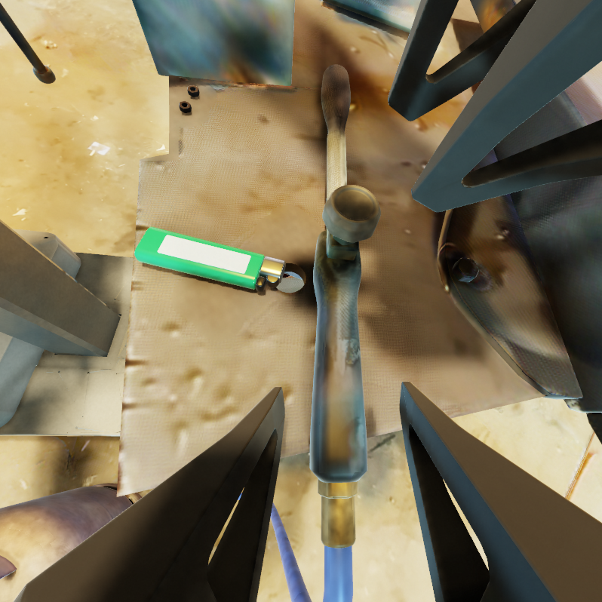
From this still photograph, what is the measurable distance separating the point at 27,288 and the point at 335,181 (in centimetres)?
63.9

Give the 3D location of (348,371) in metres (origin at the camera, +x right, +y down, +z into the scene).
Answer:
(0.024, 0.033, 0.136)

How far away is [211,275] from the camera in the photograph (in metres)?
0.17

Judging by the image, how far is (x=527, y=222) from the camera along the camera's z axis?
0.20 m

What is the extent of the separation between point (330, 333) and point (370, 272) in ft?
0.23

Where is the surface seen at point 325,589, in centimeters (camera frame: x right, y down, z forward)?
(1.1, 11.3, 11.5)

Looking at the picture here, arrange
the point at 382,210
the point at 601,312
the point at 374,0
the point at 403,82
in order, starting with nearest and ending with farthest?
the point at 403,82 → the point at 601,312 → the point at 382,210 → the point at 374,0

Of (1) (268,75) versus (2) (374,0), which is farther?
(2) (374,0)

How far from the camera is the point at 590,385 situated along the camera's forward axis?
156 mm

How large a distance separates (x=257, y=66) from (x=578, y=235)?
0.27 meters

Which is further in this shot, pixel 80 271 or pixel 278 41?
pixel 80 271

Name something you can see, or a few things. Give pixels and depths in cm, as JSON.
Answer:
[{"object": "gas torch", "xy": [329, 440], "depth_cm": 12.4}, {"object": "green lighter", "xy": [212, 265], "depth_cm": 17.4}]

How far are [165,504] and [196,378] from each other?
0.11 meters

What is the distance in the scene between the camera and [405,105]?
0.368 feet

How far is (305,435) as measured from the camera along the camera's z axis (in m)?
0.15

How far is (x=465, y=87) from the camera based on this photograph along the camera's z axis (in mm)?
104

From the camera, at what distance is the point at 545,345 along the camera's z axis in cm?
17.0

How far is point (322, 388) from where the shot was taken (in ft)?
0.44
